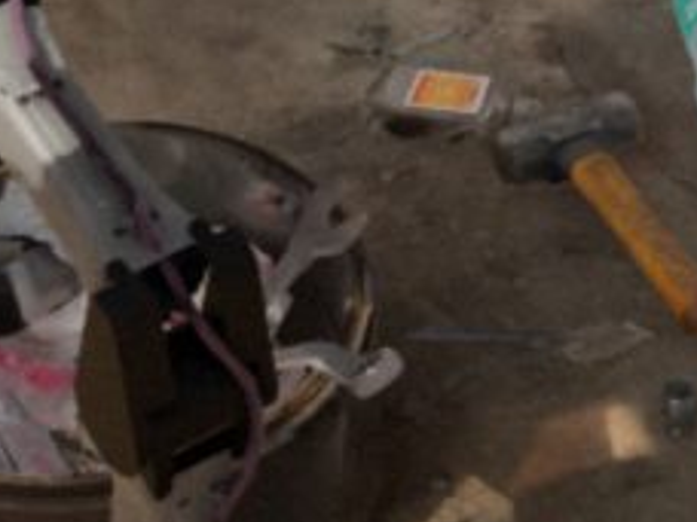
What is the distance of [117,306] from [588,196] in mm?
799

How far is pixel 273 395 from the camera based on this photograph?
253.5 cm

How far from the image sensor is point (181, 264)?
2.479 m

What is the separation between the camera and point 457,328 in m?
3.126

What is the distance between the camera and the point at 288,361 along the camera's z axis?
2897 mm

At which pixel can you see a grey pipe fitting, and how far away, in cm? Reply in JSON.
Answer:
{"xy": [683, 410], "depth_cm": 301.2}

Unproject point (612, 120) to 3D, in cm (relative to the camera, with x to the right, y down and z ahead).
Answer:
(18.2, -9.7, 323.2)

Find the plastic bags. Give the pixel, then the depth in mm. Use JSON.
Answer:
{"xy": [38, 373], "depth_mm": 3008}

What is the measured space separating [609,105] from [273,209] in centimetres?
30.0

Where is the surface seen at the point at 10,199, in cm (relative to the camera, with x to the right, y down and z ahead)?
(-22.0, -4.0, 308.0)

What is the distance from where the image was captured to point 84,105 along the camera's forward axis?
251.8 centimetres

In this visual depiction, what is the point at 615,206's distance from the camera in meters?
3.169

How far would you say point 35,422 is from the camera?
10.013 ft

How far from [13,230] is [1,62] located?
1.835 ft

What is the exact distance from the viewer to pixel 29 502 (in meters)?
2.835

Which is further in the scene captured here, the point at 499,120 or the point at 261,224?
the point at 499,120

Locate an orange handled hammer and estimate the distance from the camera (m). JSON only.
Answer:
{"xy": [557, 154], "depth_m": 3.221}

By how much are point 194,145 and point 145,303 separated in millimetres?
627
